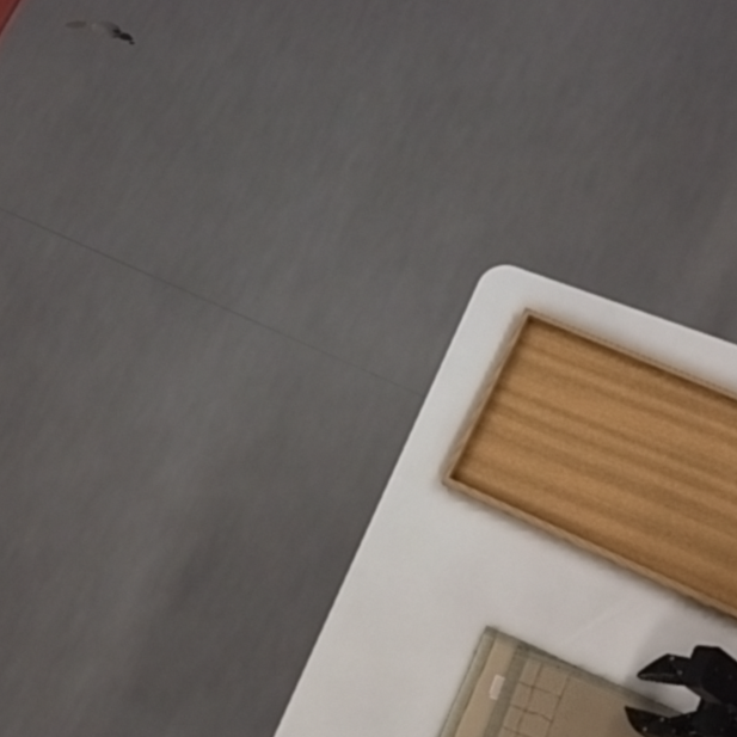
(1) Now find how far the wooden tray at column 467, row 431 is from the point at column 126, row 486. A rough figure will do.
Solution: 115 centimetres
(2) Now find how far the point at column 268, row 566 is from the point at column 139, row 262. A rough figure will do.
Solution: 74 centimetres
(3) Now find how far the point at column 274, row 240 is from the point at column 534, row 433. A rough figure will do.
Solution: 119 centimetres
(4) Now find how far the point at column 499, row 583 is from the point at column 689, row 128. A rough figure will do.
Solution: 134 centimetres
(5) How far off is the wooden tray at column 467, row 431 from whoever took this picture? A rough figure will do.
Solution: 165 centimetres
